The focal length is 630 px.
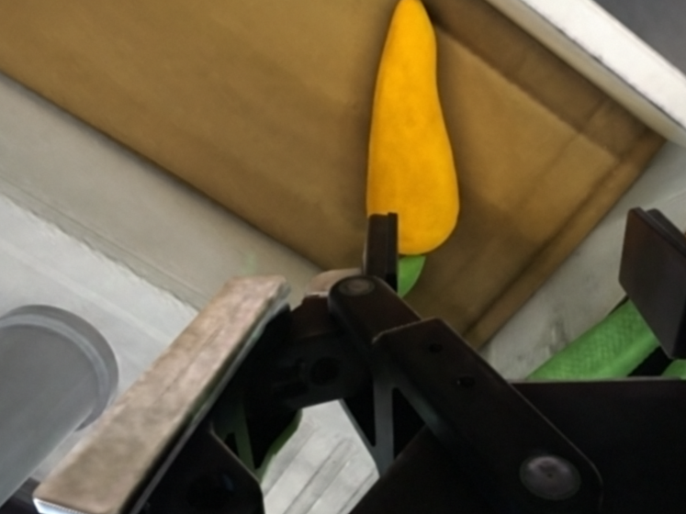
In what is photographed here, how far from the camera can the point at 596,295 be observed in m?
0.246

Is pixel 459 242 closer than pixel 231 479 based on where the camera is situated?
No

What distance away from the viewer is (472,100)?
0.907ft

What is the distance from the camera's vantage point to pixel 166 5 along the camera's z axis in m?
0.279

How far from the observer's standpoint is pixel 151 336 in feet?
0.773

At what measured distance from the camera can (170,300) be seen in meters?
0.230

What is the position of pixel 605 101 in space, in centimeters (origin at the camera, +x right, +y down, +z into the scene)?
(11.5, -6.8, 26.9)

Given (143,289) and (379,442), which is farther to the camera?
(143,289)

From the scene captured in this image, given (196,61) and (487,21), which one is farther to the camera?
(196,61)

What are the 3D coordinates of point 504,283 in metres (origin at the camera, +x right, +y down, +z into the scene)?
(0.081, 0.013, 0.310)

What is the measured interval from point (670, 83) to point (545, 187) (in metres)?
0.090

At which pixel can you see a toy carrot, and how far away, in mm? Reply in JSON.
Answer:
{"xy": [401, 87], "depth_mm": 254}

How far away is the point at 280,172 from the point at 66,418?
14.6 cm

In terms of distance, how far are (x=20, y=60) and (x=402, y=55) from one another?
178mm

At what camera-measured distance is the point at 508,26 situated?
0.262 metres

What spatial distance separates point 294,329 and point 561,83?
203 mm

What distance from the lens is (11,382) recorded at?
7.90 inches

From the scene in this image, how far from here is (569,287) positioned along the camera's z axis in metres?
0.270
